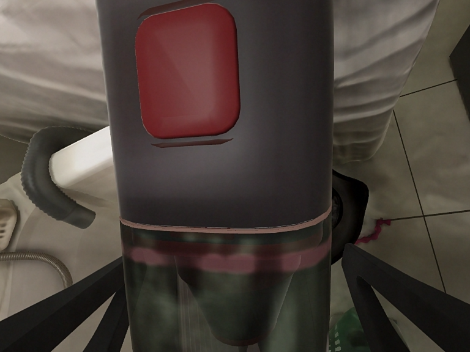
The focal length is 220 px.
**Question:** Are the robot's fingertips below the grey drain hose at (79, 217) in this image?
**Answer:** Yes.

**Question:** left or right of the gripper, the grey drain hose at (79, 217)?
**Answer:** Left.

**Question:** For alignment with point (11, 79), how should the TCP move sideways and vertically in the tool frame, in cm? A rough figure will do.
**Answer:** Left 26 centimetres / up 8 centimetres.

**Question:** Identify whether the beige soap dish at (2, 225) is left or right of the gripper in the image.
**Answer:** Left.

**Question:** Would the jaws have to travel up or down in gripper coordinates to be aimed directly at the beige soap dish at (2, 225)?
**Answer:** Down.

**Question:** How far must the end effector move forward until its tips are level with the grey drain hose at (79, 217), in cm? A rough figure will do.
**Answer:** Roughly 19 centimetres.

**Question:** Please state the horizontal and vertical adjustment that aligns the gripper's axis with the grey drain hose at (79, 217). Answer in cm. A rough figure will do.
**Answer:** Left 24 centimetres / down 10 centimetres.

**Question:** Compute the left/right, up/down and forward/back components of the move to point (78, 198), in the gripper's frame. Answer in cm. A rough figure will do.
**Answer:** Left 27 centimetres / down 10 centimetres / forward 23 centimetres.

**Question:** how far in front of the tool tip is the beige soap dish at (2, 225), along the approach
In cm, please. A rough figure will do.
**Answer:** Roughly 19 centimetres.

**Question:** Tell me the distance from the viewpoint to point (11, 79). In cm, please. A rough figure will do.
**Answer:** Roughly 24 centimetres.

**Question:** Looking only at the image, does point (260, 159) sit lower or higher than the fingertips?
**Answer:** Higher.

